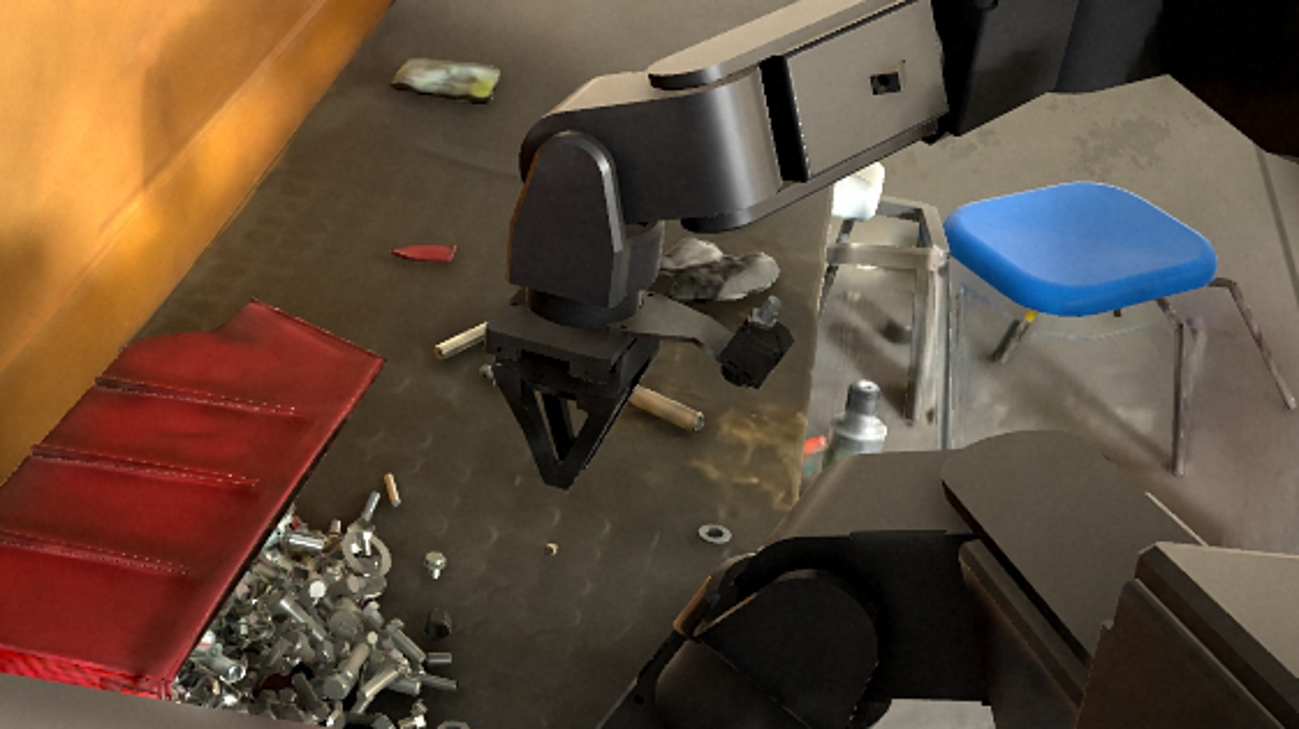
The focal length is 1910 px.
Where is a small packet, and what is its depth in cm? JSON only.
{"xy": [480, 89], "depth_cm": 158.0}
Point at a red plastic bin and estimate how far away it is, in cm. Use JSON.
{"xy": [100, 517], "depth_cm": 79.7}
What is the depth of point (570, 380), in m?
0.929
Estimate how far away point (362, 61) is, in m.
1.648
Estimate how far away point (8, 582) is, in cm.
75.4
